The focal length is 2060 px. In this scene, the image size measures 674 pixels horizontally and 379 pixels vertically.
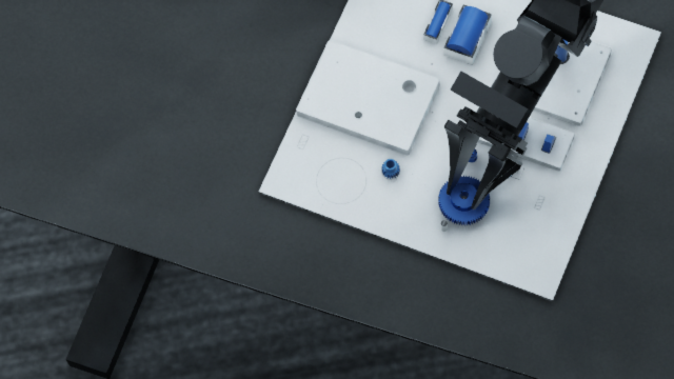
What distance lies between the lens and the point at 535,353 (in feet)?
7.995

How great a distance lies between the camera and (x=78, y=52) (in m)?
2.631

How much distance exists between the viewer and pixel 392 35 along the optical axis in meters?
2.607

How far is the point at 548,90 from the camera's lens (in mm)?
2554

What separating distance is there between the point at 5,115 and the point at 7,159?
6.2 cm

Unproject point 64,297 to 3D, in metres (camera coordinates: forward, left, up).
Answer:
(3.302, 0.435, -0.173)

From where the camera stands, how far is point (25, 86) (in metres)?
2.617

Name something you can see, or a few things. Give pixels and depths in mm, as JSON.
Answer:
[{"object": "large blue cylinder", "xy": [458, 39], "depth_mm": 2562}, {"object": "thin blue rod", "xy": [442, 7], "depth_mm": 2601}]

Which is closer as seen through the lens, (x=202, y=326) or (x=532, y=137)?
(x=532, y=137)

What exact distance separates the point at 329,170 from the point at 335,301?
17.0cm

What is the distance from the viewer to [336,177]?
253.5 centimetres

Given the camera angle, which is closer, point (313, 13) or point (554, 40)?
point (554, 40)

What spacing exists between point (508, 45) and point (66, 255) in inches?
47.17

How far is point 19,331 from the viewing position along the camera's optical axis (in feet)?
10.774

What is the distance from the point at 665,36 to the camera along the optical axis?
2.589 m

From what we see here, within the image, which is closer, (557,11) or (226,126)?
(557,11)

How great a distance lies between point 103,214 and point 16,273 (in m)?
0.822

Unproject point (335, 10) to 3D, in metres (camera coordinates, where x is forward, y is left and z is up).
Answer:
(2.633, 0.002, 0.229)
